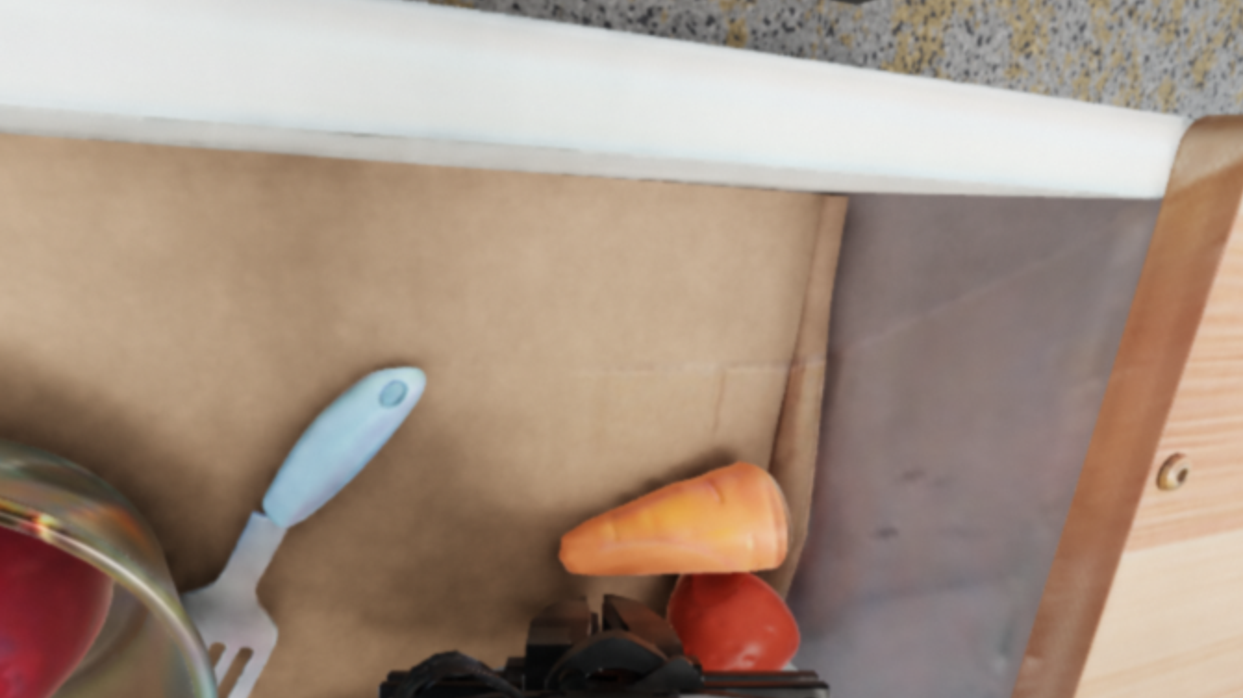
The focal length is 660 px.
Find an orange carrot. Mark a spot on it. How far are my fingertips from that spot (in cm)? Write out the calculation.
Where the fingertips would meet: pixel (599, 640), depth ≈ 18.9 cm
Orange carrot: pixel (686, 519), depth ≈ 17.8 cm
Forward = object depth - fingertip depth = 17.8 - 18.9 = -1.1 cm
Right of the fingertips ≈ 2.3 cm
Down from the fingertips ≈ -3.6 cm
Straight-line distance = √(forward² + right² + down²) = √((-1.1)² + 2.3² + (-3.6)²) = 4.4 cm
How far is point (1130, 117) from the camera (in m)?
0.107
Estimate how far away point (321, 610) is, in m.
0.167
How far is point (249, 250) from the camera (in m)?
0.132
